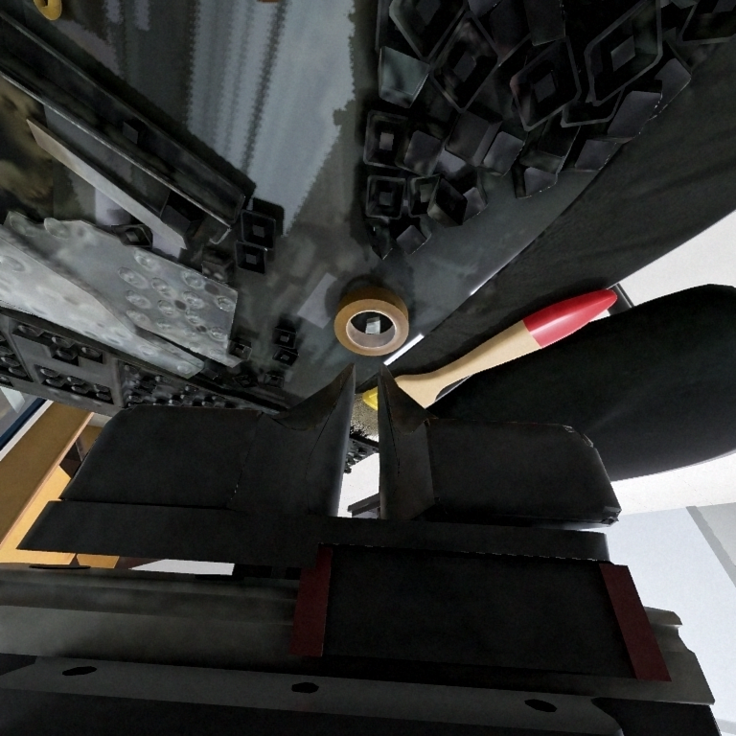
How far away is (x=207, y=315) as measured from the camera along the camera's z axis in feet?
0.668

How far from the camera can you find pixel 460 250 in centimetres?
16.0

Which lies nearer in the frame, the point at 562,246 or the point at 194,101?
the point at 194,101

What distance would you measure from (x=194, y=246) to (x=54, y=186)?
0.068 meters

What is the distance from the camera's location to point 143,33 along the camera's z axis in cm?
10.5

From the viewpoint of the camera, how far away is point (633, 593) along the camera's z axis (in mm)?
25

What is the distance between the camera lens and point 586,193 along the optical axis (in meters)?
0.134

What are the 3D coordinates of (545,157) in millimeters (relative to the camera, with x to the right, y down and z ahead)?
(72, -86, 113)

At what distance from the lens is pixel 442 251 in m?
0.161

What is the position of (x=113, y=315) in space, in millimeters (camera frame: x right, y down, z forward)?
(-183, -38, 200)

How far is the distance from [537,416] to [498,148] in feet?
1.079

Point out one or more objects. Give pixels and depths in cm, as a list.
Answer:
- white rubber dome sheet [20, 265]: 17.2 cm
- long black keycap [87, 95]: 11.7 cm

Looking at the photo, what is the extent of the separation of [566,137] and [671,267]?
79.0 cm

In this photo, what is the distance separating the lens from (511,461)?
1.20 inches

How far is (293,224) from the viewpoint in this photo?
0.155m

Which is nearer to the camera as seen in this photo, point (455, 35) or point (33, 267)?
point (455, 35)

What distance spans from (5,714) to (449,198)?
0.521 ft

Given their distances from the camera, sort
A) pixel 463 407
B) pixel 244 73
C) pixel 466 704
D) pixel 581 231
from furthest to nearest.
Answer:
pixel 463 407, pixel 581 231, pixel 244 73, pixel 466 704
